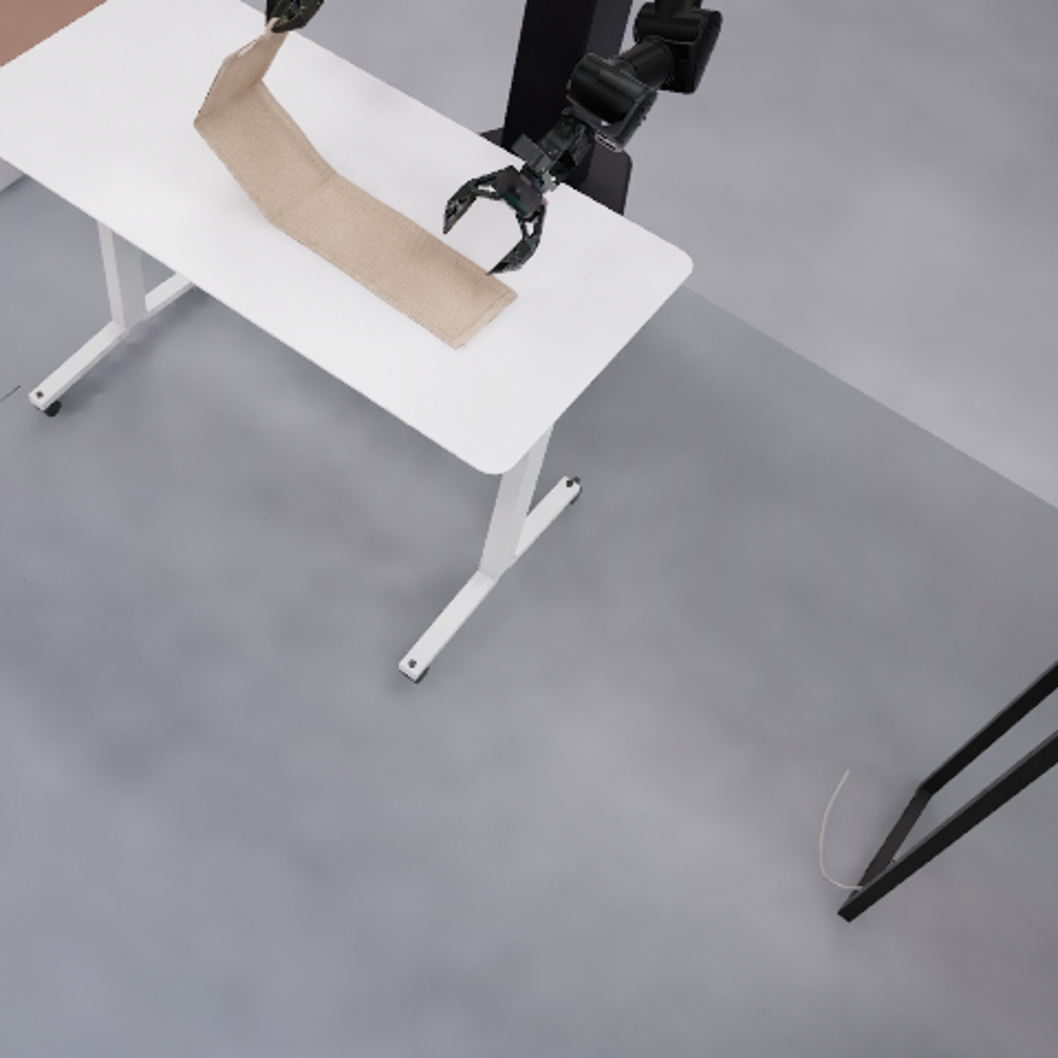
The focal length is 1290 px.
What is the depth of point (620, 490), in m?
2.85
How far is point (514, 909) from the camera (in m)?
2.33
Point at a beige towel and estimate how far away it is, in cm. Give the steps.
Pixel: (400, 270)
Opposite edges: (222, 63), (466, 343)
Apparent size = √((466 − 222)² + (343 − 63)²) = 371 px
Physical size ≈ 56.8 cm
Distance from the camera = focal length × physical size / apparent size = 1290 × 56.8 / 371 = 197.5 cm
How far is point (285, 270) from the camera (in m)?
2.07
